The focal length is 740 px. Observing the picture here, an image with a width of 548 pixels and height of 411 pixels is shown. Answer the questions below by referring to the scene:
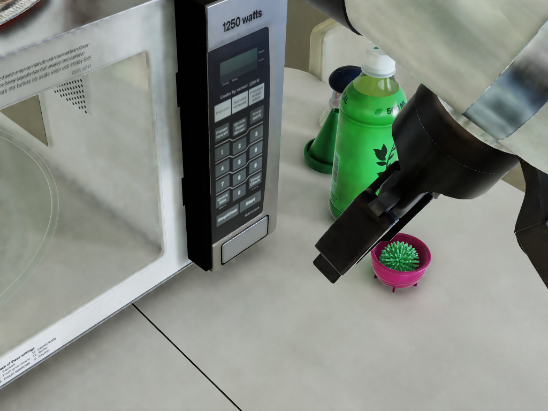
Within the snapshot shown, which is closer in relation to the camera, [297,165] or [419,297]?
[419,297]

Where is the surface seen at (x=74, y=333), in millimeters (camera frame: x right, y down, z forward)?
(-174, 111, 643)

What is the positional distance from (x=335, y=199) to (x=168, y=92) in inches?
10.54

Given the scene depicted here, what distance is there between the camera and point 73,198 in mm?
749

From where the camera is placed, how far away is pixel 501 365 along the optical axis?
0.671 meters

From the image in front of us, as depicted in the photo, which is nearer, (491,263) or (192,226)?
(192,226)

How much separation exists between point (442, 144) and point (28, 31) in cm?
27.7

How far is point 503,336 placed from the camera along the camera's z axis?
69.8cm

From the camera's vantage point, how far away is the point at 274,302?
72.1 cm

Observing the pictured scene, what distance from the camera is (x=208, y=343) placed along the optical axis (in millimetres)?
679

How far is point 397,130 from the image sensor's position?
0.453 meters

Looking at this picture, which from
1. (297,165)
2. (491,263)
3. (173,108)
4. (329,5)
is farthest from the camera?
(297,165)

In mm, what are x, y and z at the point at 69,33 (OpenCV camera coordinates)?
(-136, -115, 494)

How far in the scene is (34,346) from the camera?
2.009 feet

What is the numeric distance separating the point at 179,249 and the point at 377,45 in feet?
1.412

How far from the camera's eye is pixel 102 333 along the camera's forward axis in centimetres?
68.4

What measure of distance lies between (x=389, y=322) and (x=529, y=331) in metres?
0.133
